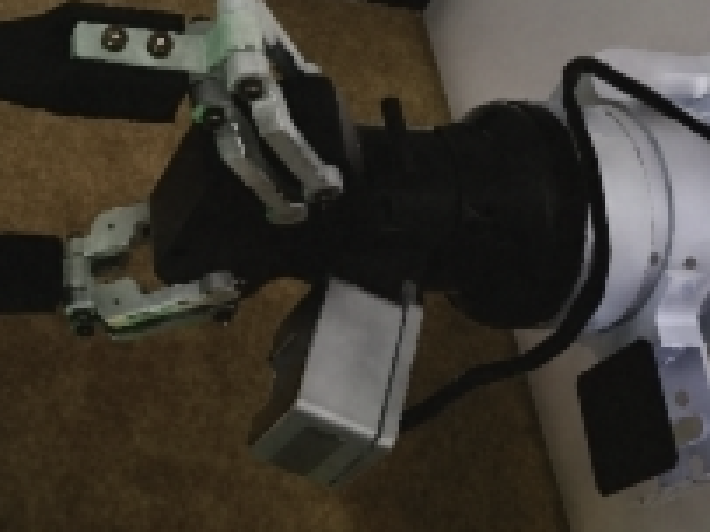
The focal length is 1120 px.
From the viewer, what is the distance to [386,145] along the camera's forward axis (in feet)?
1.017

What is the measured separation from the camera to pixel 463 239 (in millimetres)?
316

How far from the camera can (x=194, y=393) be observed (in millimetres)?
678

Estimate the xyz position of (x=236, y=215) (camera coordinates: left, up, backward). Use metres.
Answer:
(0.031, 0.013, -0.293)

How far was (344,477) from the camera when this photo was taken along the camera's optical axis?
295mm

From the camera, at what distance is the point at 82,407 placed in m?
0.643

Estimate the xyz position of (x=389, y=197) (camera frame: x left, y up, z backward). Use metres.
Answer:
(-0.009, 0.019, -0.304)

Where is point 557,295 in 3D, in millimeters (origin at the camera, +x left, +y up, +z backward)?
(-58, -8, -328)

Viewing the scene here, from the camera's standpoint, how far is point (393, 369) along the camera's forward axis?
0.933ft

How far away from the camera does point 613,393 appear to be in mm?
341

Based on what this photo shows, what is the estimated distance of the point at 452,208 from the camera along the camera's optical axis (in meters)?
0.312

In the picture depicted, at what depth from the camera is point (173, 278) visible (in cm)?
32.4
